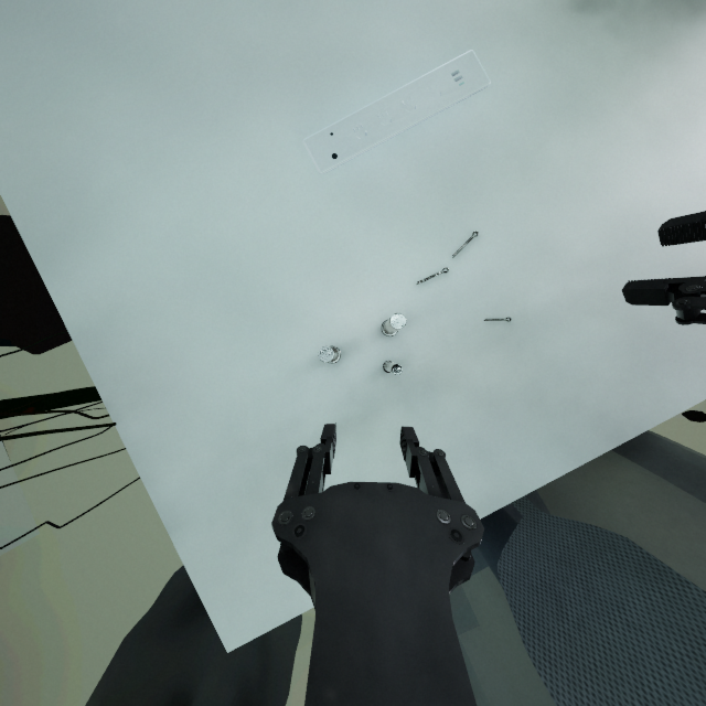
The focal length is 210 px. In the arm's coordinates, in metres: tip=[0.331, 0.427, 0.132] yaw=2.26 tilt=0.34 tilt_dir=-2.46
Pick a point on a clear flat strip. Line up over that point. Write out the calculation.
Clear flat strip: pixel (361, 132)
Where the gripper would land: (362, 395)
Error right in the image ≈ -0.011 m
Error up in the image ≈ 0.393 m
Image right, in the arm's axes = (cos(yaw), sin(yaw)) = (cos(2.26), sin(2.26)) = (-0.636, 0.772)
Image up, in the arm's axes = (-sin(yaw), cos(yaw)) = (-0.772, -0.636)
Move = error right × image right + error up × image up = -0.011 × (-0.636, 0.772) + 0.393 × (-0.772, -0.636) = (-0.296, -0.258) m
Goal = tip + move = (0.331, 0.427) + (-0.296, -0.258) = (0.035, 0.169) m
Length of the move = √((-0.296)² + (-0.258)²) = 0.393 m
Lined up before the move (within 0.02 m)? 0.393 ≥ 0.02, so no
